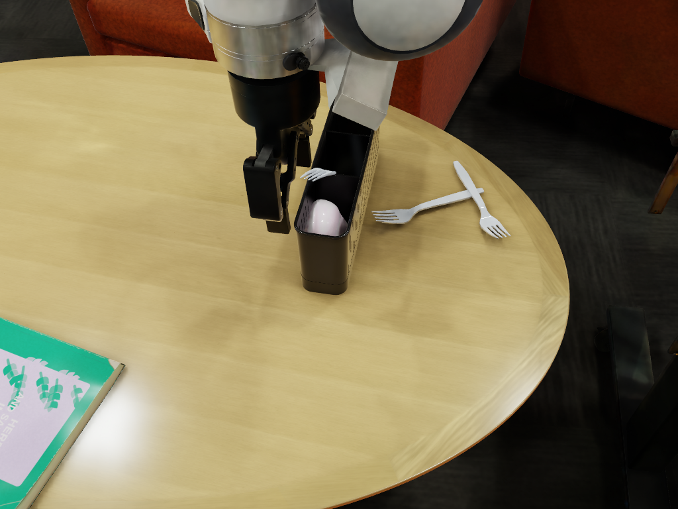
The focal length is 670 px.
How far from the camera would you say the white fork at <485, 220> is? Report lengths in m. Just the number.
0.865
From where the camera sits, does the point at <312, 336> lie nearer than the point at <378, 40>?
Nope
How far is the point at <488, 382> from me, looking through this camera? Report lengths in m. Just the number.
0.725
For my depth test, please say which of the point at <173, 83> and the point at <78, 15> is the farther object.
point at <78, 15>
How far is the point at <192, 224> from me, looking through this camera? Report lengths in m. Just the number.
0.887
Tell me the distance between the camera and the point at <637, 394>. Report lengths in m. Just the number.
1.217
